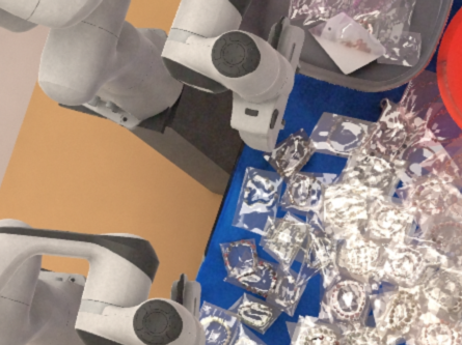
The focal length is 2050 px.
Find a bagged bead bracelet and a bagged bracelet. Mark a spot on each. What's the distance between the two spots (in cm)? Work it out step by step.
Bagged bead bracelet: at (427, 200), depth ~ 341.6 cm
Bagged bracelet: at (367, 260), depth ~ 342.7 cm
Offset across the image ~ 14.1 cm
Depth offset = 342.7 - 341.6 = 1.1 cm
Straight-line distance = sqrt(offset across the image**2 + depth offset**2) = sqrt(14.1**2 + 1.1**2) = 14.1 cm
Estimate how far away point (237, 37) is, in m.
2.998
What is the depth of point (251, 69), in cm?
299.6
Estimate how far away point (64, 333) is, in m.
3.466
